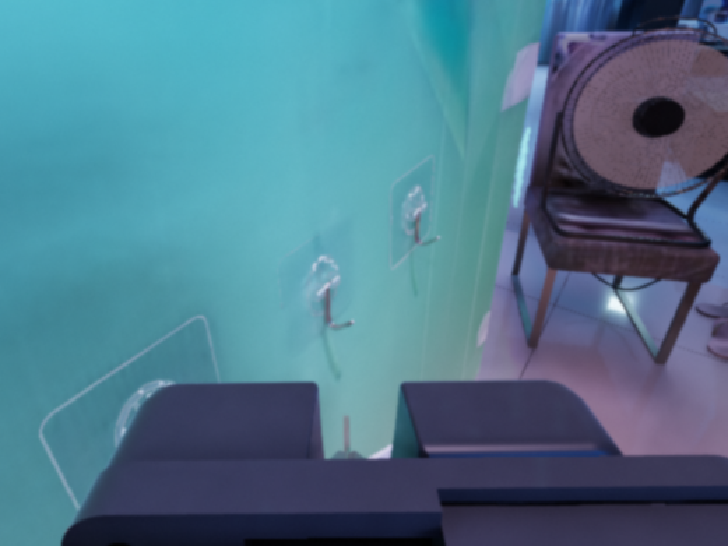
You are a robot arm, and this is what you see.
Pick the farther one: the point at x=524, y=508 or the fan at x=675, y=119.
the fan at x=675, y=119
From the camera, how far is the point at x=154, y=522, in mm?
37mm
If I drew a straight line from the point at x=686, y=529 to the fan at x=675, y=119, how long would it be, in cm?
155.2cm
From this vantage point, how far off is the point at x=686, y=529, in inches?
1.6in
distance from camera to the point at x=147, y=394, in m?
0.143m
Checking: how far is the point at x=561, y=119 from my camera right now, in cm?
141.9cm
